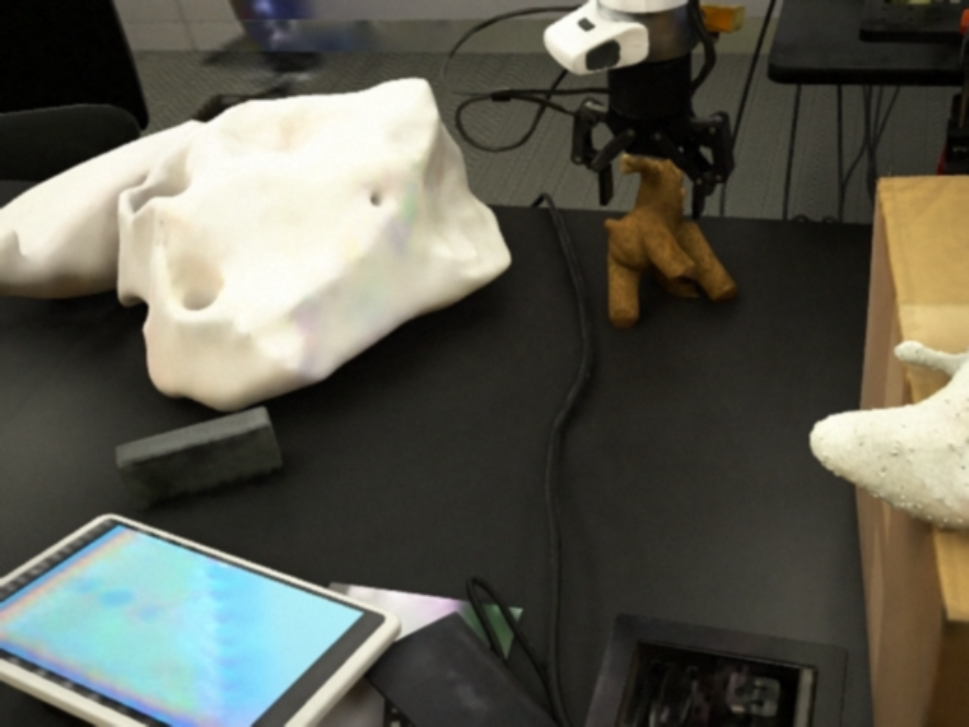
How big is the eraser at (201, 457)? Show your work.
Physical size ≈ 12.8 cm
Edges: (122, 480), (275, 436)
Size in pixels = √((275 − 122)² + (480 − 436)²) = 159 px
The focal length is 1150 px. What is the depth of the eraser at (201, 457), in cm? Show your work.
Distance from the camera = focal length × physical size ÷ size in pixels = 1150 × 12.8 ÷ 159 = 92.6 cm
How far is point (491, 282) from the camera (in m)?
1.164
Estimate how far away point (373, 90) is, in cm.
110.3
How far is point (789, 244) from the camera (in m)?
1.148
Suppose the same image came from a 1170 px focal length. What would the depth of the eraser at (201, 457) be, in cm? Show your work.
Distance from the camera = focal length × physical size ÷ size in pixels = 1170 × 12.8 ÷ 159 = 94.2 cm
